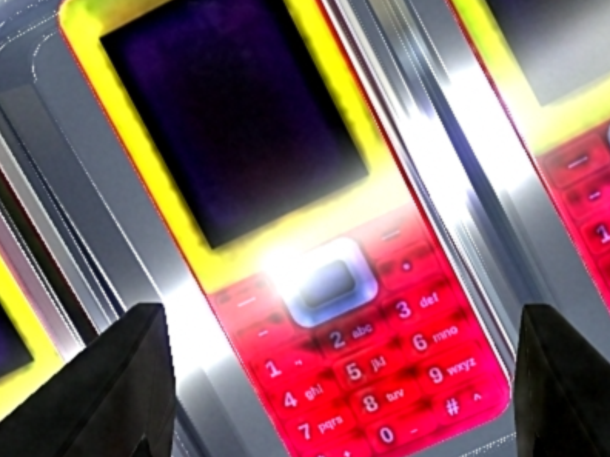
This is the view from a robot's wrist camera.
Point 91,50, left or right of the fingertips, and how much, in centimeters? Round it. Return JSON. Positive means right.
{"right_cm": -5}
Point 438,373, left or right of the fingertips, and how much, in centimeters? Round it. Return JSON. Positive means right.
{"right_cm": 2}
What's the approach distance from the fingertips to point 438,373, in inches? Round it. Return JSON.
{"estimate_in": 3}
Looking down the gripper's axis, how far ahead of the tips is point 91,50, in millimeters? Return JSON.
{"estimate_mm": 115}
